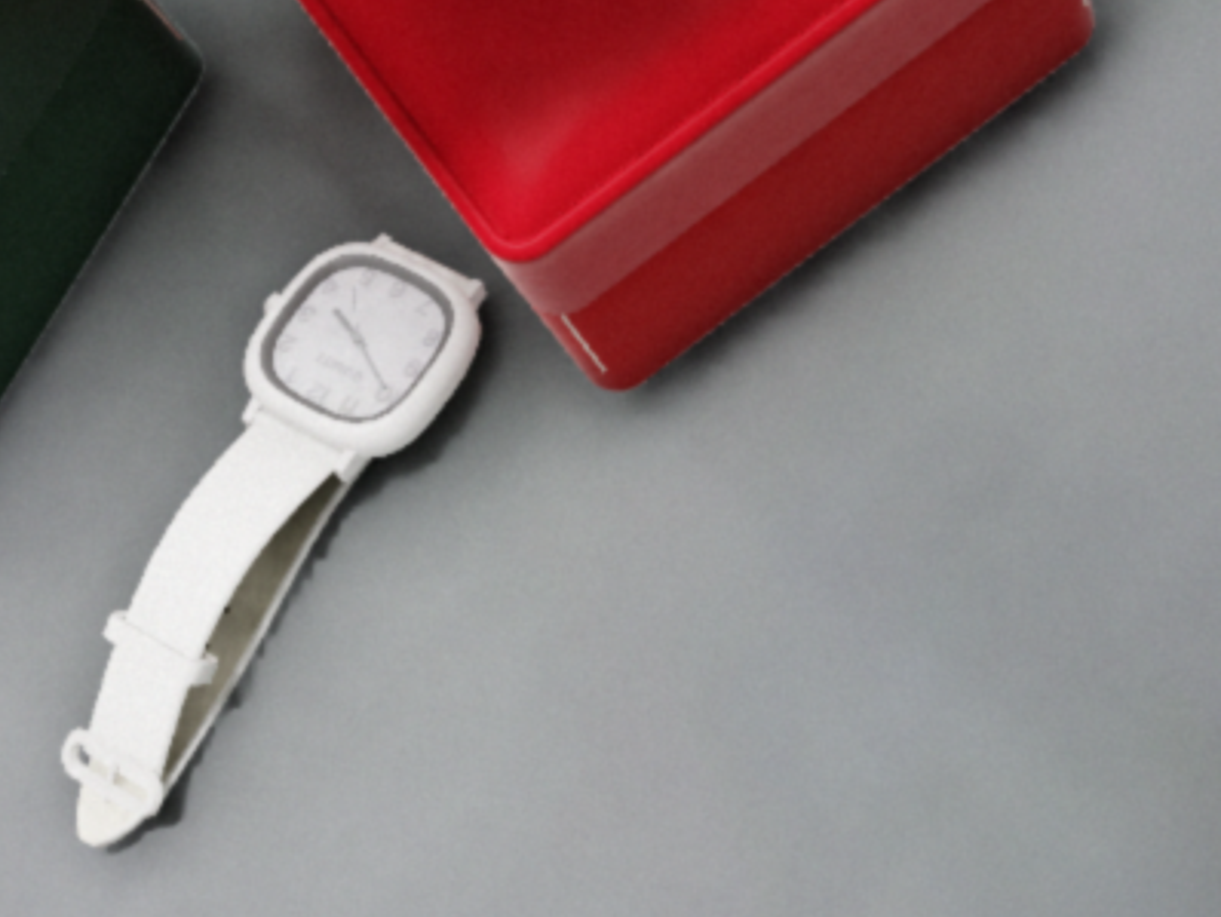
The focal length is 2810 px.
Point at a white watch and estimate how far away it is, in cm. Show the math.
Position in the image: (182, 642)
Endpoints: (64, 765), (423, 256)
Size in the image = √((423 − 64)² + (765 − 256)²) = 623 px
True size ≈ 9.8 cm
Distance = focal length × true size ÷ size in the image = 2810 × 9.8 ÷ 623 = 44.2 cm
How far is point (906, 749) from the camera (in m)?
0.419
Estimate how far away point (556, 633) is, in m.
0.440
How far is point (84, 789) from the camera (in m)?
0.444
